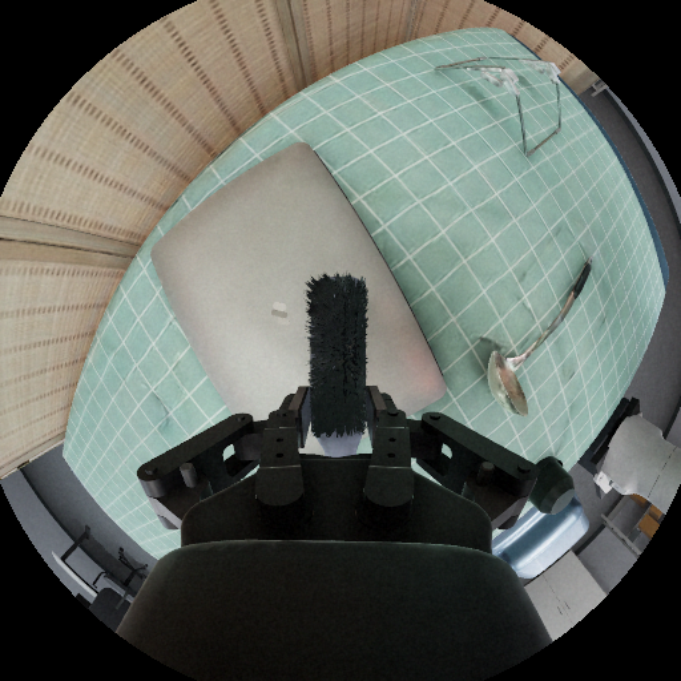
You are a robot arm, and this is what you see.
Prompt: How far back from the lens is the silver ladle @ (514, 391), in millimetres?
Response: The silver ladle @ (514, 391) sits about 238 mm away.

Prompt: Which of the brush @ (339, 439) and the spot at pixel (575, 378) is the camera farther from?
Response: Looks like the spot at pixel (575, 378).

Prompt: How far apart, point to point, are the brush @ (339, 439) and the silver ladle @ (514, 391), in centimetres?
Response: My estimate is 21.4 cm.

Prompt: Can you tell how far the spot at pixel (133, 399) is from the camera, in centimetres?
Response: That's 26.2 cm.

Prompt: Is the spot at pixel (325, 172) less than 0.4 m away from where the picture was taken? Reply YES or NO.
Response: YES

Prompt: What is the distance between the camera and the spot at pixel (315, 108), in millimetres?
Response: Approximately 205 mm.

